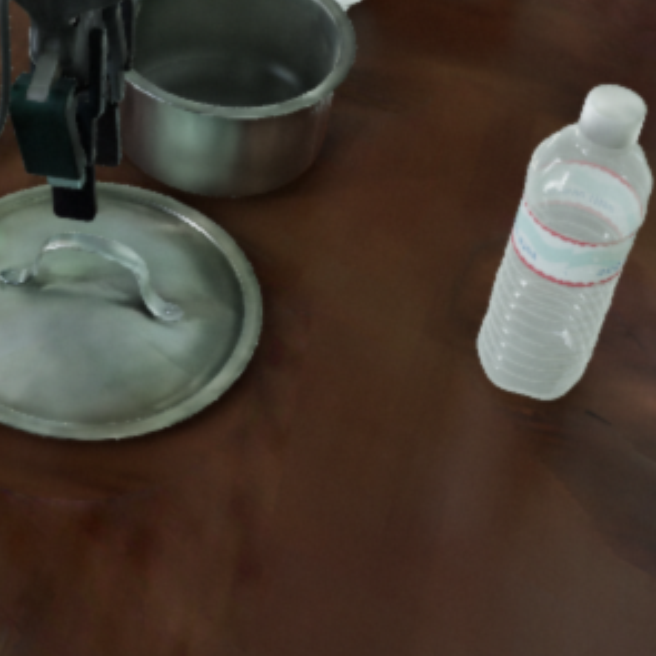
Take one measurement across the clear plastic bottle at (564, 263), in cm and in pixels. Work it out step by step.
Actual span ≈ 6.1 cm
Edges: (507, 245), (618, 281)
Span in pixels = √((618 − 507)² + (281 − 245)²) = 117 px
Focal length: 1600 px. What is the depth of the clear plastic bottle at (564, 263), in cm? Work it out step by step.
Depth = focal length × actual span / span in pixels = 1600 × 6.1 / 117 = 83.4 cm
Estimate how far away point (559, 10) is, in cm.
115.4
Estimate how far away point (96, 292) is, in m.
0.89
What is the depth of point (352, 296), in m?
0.94
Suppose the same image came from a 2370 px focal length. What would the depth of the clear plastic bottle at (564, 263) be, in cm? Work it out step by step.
Depth = focal length × actual span / span in pixels = 2370 × 6.1 / 117 = 123.6 cm
